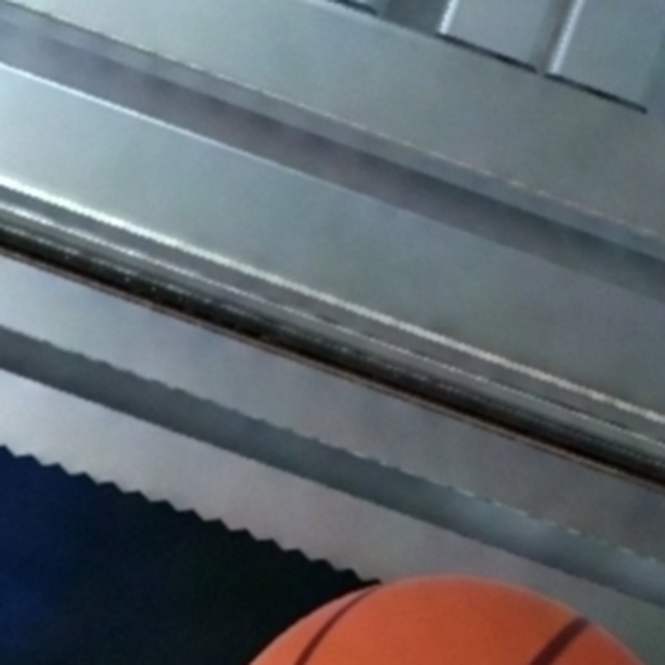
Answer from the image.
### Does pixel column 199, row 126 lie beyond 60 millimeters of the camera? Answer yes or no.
yes

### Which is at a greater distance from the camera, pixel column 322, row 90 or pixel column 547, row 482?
pixel column 547, row 482

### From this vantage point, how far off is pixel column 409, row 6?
144 millimeters

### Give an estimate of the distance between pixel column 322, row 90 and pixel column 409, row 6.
25 millimeters

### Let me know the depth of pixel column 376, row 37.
131 millimeters

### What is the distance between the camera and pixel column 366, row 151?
141 millimeters

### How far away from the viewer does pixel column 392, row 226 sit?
127 millimeters

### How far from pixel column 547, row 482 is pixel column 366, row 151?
90 millimeters

